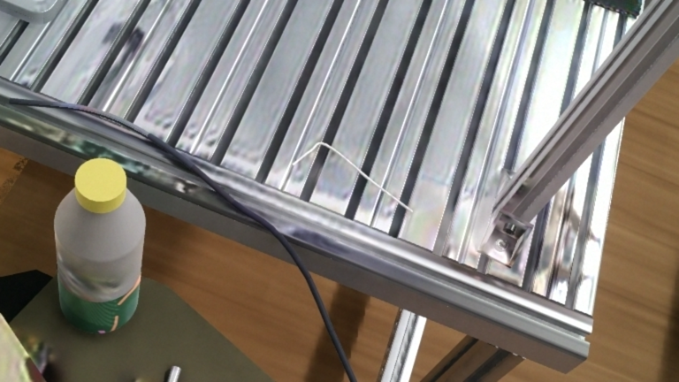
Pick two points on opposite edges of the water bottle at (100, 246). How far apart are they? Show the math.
Physical size: about 5.9 cm
Edge pixels: (55, 246), (143, 246)
Size in the image = 143 - 55 = 88 px
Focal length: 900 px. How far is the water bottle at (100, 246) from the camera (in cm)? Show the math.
Distance = focal length * physical size / size in the image = 900 * 5.9 / 88 = 60.3 cm
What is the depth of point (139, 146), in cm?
73.5
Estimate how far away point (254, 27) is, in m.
0.825
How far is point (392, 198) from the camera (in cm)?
76.8
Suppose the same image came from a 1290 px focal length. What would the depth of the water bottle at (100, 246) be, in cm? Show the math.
Distance = focal length * physical size / size in the image = 1290 * 5.9 / 88 = 86.5 cm
